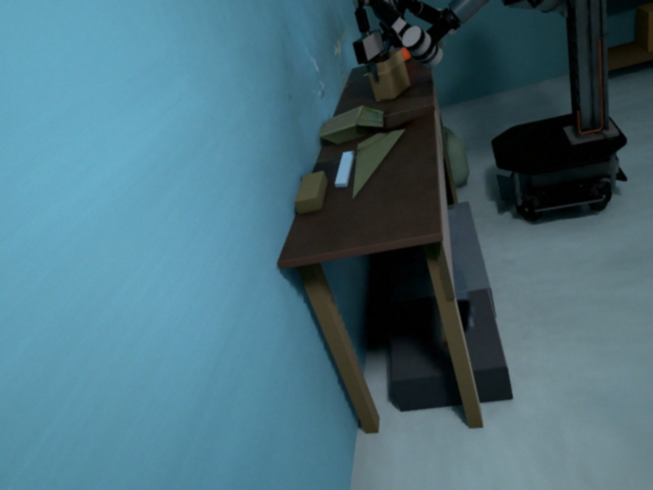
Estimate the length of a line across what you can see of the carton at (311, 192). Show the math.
Actual size ≈ 7.8 cm
Edge pixels: (298, 189), (323, 195)
Size in the image = sqrt((323 - 298)^2 + (195 - 189)^2) = 26 px
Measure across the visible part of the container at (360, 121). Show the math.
Actual size ≈ 24.4 cm
Edge pixels: (320, 133), (383, 115)
Size in the image = sqrt((383 - 320)^2 + (133 - 115)^2) = 66 px
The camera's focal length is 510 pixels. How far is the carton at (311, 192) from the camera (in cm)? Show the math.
Depth = focal length * actual size / size in the image = 510 * 7.8 / 26 = 153.0 cm
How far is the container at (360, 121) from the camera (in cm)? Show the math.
Depth = focal length * actual size / size in the image = 510 * 24.4 / 66 = 188.5 cm
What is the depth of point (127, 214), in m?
0.77
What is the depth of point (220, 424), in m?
0.92
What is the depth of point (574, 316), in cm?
183.9
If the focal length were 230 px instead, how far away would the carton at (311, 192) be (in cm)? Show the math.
Depth = focal length * actual size / size in the image = 230 * 7.8 / 26 = 69.0 cm
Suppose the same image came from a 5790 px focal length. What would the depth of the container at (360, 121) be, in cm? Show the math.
Depth = focal length * actual size / size in the image = 5790 * 24.4 / 66 = 2140.5 cm
